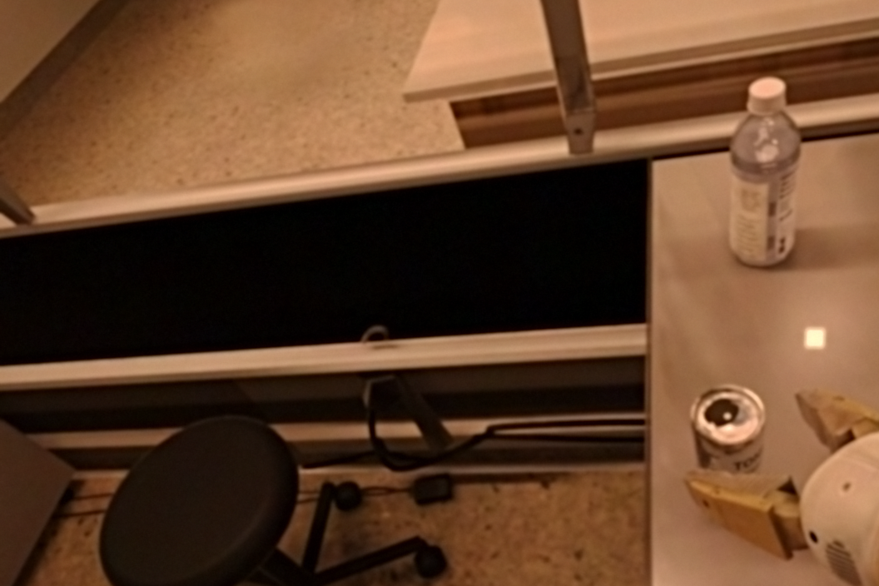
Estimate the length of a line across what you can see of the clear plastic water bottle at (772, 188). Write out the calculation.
Real size: about 6.2 cm
Opposite edges: (731, 188), (796, 188)
Apparent size = 796 - 731 = 65 px
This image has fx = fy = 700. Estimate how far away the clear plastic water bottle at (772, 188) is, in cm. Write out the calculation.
Distance from the camera = focal length * real size / apparent size = 700 * 6.2 / 65 = 66.8 cm
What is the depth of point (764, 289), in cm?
74.8
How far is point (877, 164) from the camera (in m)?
0.823
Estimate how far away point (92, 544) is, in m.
1.795
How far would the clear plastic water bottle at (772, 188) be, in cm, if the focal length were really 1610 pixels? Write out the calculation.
Distance from the camera = focal length * real size / apparent size = 1610 * 6.2 / 65 = 153.6 cm
